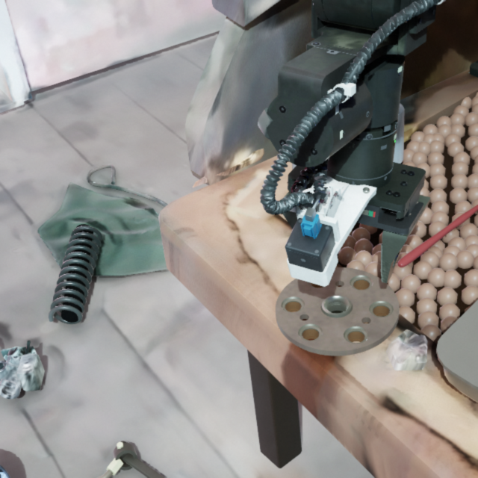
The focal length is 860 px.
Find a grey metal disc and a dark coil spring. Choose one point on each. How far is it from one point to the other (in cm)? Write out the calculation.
Grey metal disc: pixel (366, 301), depth ≈ 80.9 cm
Dark coil spring: pixel (78, 273), depth ≈ 151.2 cm
Difference in the image plane ≈ 40.3 cm
Depth difference = 151.2 − 80.9 = 70.3 cm
Total distance = √(difference in the image plane² + depth difference²) = √(40.3² + 70.3²) = 81.0 cm
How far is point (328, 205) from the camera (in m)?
0.641
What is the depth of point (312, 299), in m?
0.818
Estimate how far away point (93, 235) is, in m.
1.574
